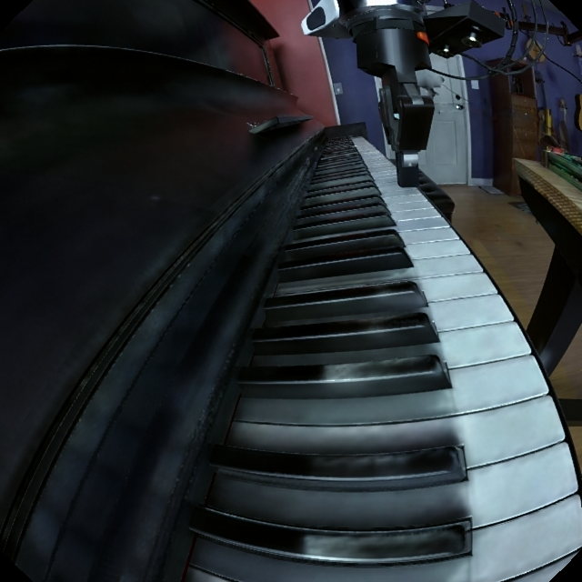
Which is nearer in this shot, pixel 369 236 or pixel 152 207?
pixel 152 207

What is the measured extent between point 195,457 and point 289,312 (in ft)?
0.318

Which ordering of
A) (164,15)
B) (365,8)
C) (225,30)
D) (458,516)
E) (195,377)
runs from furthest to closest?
(225,30)
(164,15)
(365,8)
(195,377)
(458,516)

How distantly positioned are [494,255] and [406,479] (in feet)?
5.928

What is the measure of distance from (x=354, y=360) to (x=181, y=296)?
8.3 cm

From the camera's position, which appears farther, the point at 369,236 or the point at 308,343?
the point at 369,236

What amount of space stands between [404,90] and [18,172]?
0.264 m

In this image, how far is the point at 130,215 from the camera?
91 mm

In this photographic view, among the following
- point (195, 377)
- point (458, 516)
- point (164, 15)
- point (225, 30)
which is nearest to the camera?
point (458, 516)

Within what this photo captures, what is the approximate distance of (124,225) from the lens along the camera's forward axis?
0.282 ft

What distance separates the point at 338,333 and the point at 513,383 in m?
0.088

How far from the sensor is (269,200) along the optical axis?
22.1cm

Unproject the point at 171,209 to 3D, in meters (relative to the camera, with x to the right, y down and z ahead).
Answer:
(-0.053, -0.036, 0.107)

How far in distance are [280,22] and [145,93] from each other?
131.3 cm

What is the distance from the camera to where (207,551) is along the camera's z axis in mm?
62

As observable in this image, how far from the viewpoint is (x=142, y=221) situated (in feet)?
0.304

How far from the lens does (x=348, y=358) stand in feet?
0.410

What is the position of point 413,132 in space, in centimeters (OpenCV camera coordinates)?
(10.3, -13.4, 18.2)

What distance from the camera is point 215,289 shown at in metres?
0.129

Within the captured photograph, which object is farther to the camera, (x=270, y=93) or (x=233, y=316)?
(x=270, y=93)

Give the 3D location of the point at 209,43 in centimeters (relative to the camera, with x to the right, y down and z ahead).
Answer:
(-17.0, -51.7, 37.0)

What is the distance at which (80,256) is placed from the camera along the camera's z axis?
67 mm

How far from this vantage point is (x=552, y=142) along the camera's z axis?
1.064 feet
